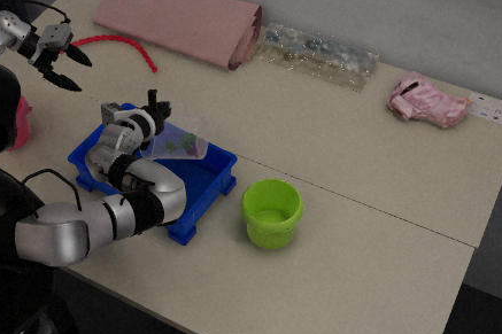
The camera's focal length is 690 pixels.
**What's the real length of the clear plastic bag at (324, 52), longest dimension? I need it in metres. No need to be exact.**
0.3 meters

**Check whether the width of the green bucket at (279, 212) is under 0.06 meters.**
No

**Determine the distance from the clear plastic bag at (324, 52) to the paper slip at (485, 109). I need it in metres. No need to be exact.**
0.4 meters

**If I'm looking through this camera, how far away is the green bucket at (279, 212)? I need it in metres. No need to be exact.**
1.4 meters

